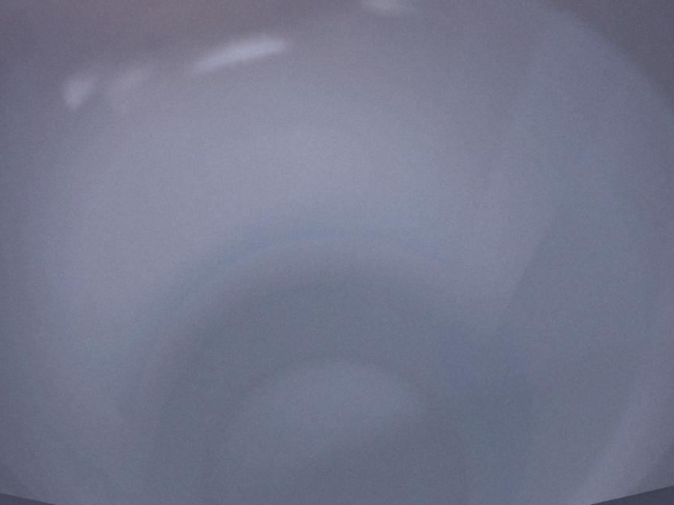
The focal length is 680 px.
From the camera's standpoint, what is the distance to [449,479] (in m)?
0.176

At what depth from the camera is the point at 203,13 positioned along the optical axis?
0.309ft

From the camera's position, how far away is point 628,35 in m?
0.079

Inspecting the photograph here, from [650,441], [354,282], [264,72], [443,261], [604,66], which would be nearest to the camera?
[650,441]

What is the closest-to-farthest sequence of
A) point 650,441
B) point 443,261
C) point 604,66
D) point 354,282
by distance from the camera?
1. point 650,441
2. point 604,66
3. point 443,261
4. point 354,282

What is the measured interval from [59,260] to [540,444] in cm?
8.2

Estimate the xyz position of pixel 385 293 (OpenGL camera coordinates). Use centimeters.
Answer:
(1.1, -0.9, -15.9)

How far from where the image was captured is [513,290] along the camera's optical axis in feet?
0.408

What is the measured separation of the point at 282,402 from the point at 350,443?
0.022 meters

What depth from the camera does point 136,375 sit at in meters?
0.124

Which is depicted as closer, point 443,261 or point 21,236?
point 21,236

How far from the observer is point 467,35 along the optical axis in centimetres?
9.7

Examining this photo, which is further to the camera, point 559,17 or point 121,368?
point 121,368

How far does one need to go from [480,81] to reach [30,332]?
0.232 ft

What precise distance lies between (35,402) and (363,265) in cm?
8.5

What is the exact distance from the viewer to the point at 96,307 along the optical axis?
0.347 ft

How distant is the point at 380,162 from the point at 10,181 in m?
0.064

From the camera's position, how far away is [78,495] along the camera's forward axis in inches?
2.86

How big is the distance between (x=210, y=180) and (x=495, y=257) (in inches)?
2.09

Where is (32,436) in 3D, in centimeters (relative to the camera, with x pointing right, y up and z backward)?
(-3.2, -1.9, -7.2)

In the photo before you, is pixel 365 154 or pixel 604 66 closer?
pixel 604 66

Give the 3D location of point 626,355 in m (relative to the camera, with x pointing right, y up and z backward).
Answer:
(0.036, -0.013, -0.086)

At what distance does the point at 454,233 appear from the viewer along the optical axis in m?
0.130
